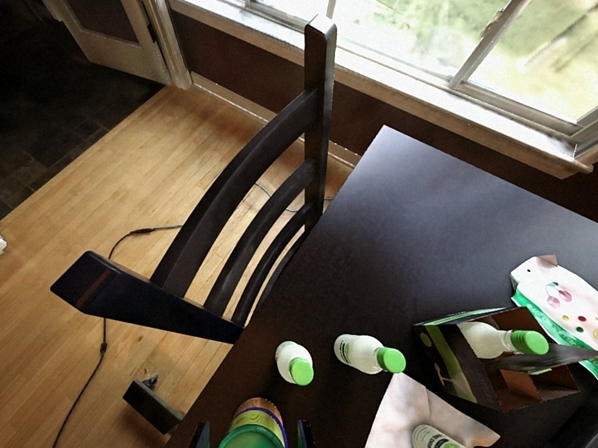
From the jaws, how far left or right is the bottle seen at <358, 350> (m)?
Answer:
Right by 0.135 m
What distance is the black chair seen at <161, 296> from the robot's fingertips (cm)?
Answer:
13.4 cm
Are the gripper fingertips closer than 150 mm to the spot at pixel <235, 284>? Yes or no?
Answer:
No
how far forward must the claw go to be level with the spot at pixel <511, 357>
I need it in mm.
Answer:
158 mm
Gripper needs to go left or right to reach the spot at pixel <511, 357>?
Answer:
Right
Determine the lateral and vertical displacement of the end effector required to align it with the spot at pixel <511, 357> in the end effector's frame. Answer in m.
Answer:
Right by 0.337 m and down by 0.014 m
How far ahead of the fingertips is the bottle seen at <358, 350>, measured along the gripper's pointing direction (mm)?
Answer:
167 mm
